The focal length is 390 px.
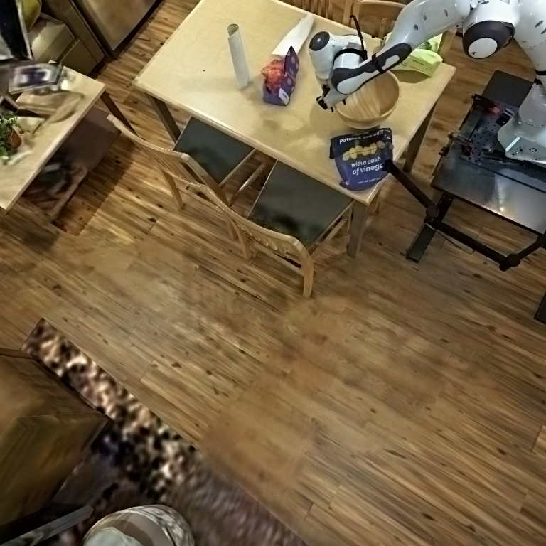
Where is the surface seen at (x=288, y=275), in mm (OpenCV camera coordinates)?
(95, 15, 2348)

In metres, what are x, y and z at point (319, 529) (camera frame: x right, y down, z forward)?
(0.229, 1.260, 1.942)

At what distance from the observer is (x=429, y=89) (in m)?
1.694

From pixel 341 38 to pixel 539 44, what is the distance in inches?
21.57

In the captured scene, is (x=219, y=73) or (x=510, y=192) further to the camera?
(x=219, y=73)

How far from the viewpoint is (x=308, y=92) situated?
1.772 meters

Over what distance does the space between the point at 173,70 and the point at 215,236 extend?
955mm

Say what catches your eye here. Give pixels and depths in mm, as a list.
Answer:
- white roll [241, 79]: 1774 mm
- wooden chair [314, 207]: 1948 mm
- white sheet [304, 23]: 1843 mm
- packet [284, 86]: 1733 mm

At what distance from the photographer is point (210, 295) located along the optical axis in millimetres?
2378

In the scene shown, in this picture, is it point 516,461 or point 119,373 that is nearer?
point 516,461

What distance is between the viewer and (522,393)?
1998 mm

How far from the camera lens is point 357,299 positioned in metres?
2.251

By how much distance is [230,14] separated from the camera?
1.975 metres

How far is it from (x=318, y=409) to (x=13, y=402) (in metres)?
1.495

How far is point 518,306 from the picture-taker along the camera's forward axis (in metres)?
2.124

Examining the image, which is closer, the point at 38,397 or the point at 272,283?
the point at 38,397

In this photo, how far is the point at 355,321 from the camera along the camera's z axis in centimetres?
221.6

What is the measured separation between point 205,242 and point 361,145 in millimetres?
1262
